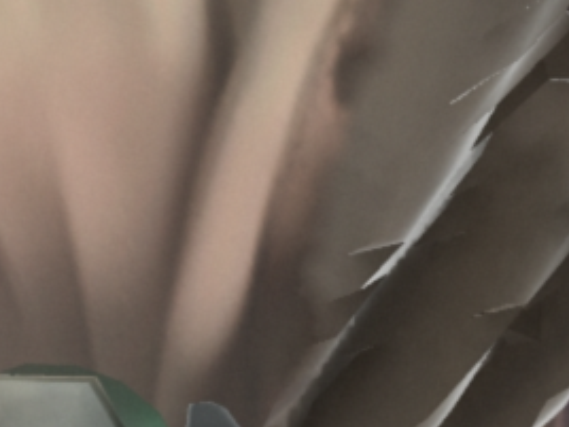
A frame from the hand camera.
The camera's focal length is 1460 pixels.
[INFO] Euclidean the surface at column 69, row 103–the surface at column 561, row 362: 7.4 cm
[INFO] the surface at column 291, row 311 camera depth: 15.6 cm
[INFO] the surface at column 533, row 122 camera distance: 17.2 cm
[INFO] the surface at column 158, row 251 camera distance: 15.7 cm
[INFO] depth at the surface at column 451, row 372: 17.1 cm
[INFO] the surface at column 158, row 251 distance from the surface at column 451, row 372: 3.9 cm
